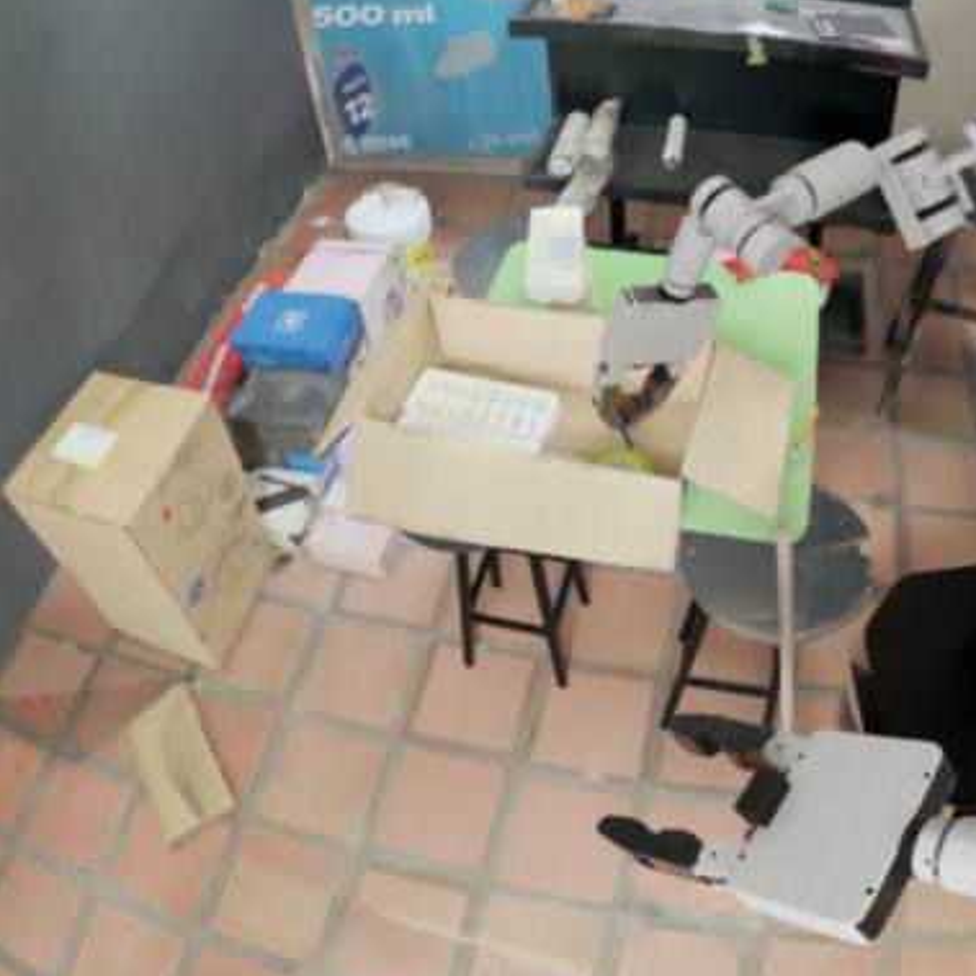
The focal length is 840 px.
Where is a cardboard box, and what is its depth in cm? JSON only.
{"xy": [240, 552], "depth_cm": 191.2}
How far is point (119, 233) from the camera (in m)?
2.25
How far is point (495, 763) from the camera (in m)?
1.67
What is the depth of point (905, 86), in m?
2.57
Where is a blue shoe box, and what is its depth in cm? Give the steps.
Location: (276, 341)
Opposite edges: (234, 327), (360, 332)
Span in the image = √((360 - 234)² + (332 - 327)²) = 126 px
True span ≈ 34.8 cm
Depth = focal length × true span / span in the image = 840 × 34.8 / 126 = 232.0 cm
